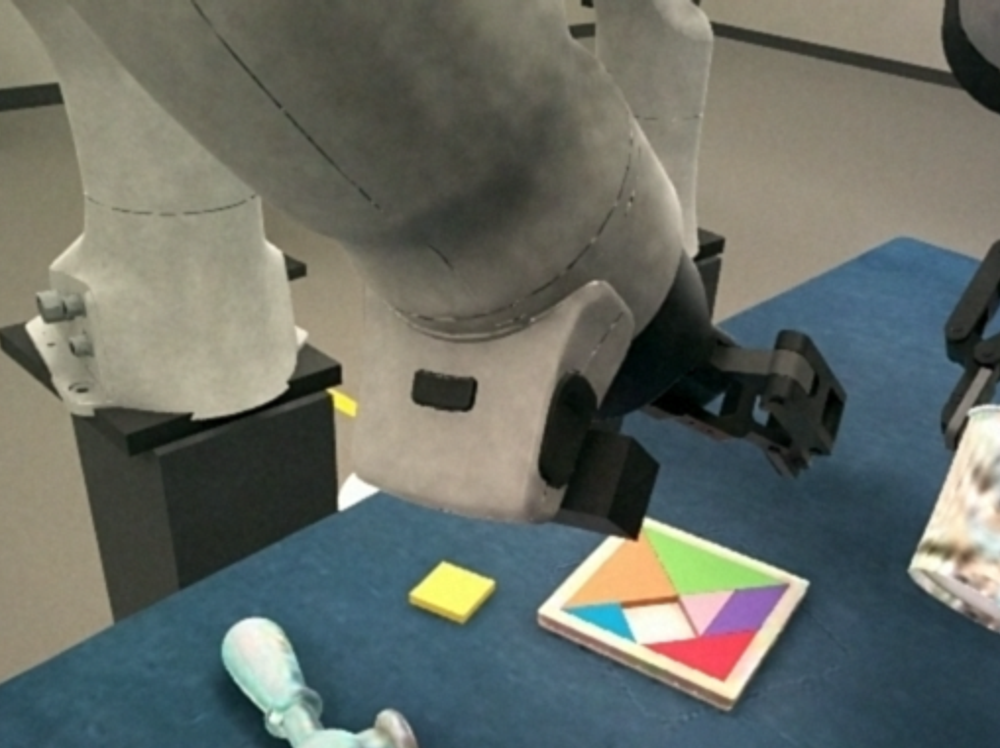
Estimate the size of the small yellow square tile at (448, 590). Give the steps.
True size ≈ 3.6 cm
Edges: (424, 581), (481, 603)
Size in pixels = √((481 − 424)² + (603 − 581)²) = 61 px
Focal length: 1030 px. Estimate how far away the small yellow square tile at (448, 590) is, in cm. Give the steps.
Depth = focal length × true size ÷ size in pixels = 1030 × 3.6 ÷ 61 = 60.8 cm
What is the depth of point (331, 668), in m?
0.531
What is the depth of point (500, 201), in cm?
23.8
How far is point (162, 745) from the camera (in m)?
0.480
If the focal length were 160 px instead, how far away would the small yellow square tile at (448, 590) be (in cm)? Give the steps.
Depth = focal length × true size ÷ size in pixels = 160 × 3.6 ÷ 61 = 9.4 cm
